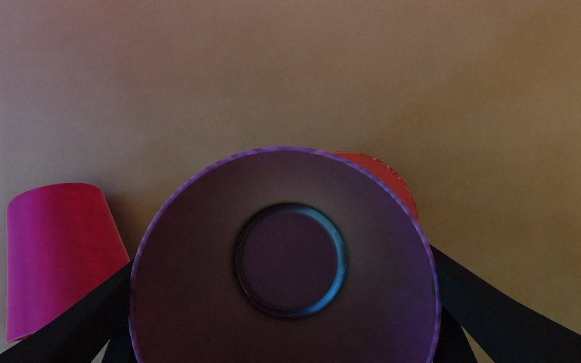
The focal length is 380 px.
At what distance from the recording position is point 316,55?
0.29 m

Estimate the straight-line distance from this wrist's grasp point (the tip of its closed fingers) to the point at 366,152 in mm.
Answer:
193

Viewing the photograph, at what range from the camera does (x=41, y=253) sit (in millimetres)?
216

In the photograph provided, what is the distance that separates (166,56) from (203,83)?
3.7 cm

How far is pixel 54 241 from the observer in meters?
0.22

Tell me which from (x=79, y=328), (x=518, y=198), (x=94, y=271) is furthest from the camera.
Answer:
(x=518, y=198)

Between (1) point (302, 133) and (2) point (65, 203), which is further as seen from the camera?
(1) point (302, 133)

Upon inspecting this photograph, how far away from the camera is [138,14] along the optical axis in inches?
11.63

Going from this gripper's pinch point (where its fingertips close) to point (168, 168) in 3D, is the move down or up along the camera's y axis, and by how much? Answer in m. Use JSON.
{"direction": "up", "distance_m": 0.035}

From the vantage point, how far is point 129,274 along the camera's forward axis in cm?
9.5

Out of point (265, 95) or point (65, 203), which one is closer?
point (65, 203)

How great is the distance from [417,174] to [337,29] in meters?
0.13

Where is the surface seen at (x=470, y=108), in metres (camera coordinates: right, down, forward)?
(0.139, -0.057, 0.290)

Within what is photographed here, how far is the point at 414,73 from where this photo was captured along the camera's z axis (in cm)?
29.2

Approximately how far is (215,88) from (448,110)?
0.18m

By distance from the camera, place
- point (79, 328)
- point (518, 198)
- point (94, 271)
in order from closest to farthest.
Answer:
point (79, 328) → point (94, 271) → point (518, 198)

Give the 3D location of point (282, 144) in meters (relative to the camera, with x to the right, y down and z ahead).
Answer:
(-0.006, -0.029, 0.288)

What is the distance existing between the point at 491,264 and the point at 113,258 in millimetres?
267

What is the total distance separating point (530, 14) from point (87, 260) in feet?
1.20

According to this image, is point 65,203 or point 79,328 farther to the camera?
point 65,203

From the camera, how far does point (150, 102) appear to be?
0.29 m

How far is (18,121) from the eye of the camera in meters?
0.29

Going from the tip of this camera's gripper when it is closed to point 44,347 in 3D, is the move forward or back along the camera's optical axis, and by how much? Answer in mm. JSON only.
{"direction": "back", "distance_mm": 44}

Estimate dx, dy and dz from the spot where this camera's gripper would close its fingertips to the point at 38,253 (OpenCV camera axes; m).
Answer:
(-0.143, 0.017, 0.105)

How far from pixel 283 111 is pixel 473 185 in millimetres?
156

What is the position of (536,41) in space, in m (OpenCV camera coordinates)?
(0.193, -0.110, 0.294)

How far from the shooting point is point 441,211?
284 millimetres
